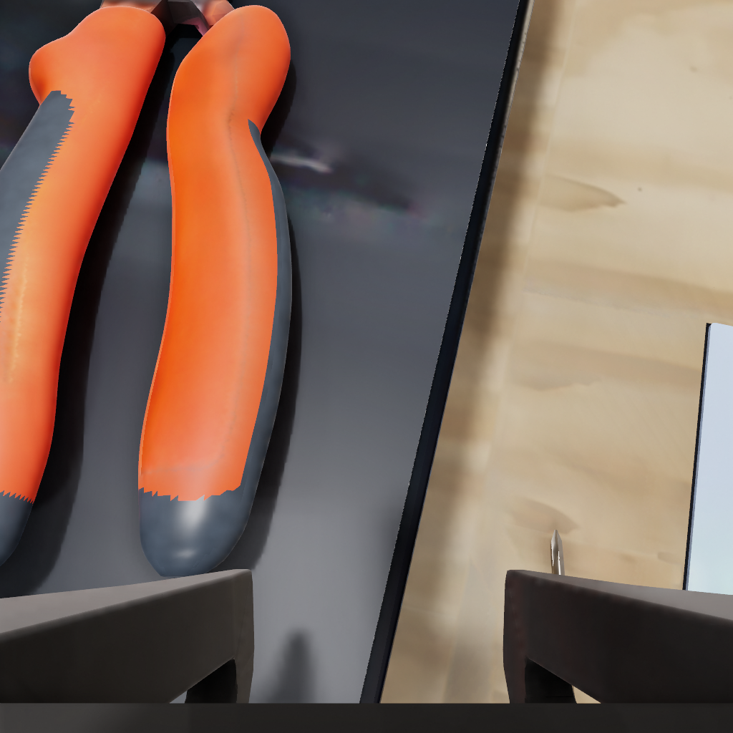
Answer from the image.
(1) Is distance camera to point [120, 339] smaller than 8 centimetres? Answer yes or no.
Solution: no
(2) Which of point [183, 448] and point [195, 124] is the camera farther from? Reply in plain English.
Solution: Point [195, 124] is further.
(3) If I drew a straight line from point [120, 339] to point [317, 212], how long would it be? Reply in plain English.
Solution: Close to 5.5 centimetres.
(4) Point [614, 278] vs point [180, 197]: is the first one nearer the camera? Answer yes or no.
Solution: no
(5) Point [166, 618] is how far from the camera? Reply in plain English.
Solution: Its depth is about 6.9 centimetres.
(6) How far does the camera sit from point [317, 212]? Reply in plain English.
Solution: It's roughly 19.4 centimetres from the lens.
